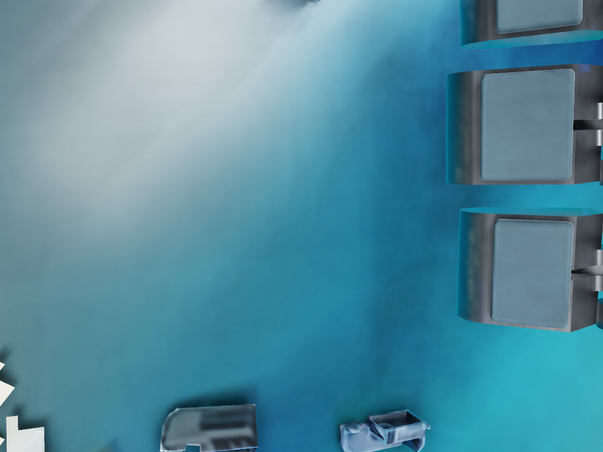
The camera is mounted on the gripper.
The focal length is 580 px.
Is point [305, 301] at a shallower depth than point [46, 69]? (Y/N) N
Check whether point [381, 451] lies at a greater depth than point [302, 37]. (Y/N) Y
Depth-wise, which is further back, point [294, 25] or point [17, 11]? point [294, 25]
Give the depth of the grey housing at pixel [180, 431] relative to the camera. 13.6 centimetres
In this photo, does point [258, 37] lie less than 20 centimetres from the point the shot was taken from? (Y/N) Y
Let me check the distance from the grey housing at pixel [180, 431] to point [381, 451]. 6.2 centimetres
